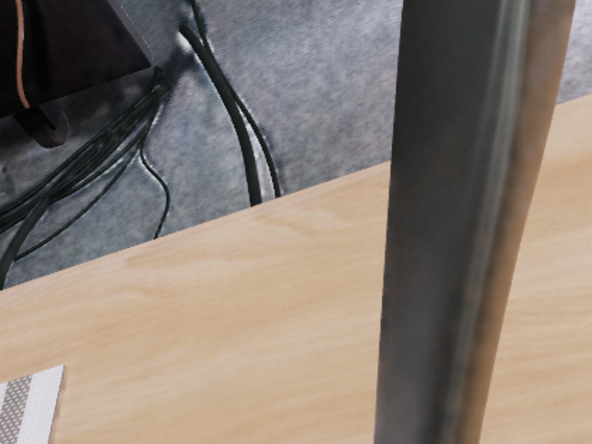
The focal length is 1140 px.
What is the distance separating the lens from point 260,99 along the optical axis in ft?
5.240

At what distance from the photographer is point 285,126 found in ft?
5.014

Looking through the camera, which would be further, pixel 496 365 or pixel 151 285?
pixel 151 285

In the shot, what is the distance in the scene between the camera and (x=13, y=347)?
442 millimetres

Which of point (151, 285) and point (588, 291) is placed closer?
point (588, 291)

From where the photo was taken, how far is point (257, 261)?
41.2cm

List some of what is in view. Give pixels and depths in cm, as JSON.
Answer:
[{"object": "silver utensil", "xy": [474, 181], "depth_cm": 8.6}]

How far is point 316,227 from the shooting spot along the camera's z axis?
40.9 centimetres

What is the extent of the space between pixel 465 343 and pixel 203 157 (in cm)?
148.2

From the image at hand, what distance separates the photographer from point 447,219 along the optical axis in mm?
90

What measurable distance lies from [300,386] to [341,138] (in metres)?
1.108

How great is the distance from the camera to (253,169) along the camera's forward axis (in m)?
1.471

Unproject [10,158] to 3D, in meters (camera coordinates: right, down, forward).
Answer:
(-0.443, -0.098, 1.794)

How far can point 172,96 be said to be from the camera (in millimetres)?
1704

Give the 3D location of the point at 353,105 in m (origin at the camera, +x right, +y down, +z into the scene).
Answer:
(0.074, -0.151, 1.493)

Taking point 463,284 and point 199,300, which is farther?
point 199,300

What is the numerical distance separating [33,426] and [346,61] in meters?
1.210

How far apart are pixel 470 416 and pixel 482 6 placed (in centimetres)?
3.5
